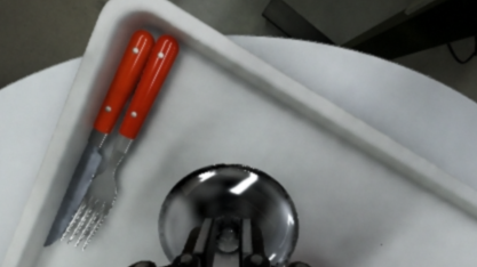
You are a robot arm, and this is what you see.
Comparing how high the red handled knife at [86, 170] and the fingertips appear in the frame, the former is higher.
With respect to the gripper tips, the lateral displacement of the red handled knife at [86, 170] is 12.3 centimeters left.
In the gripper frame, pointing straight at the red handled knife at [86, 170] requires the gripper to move up.
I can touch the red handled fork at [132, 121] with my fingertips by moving 7.8 centimeters left, 6.6 centimeters up and 5.4 centimeters forward.
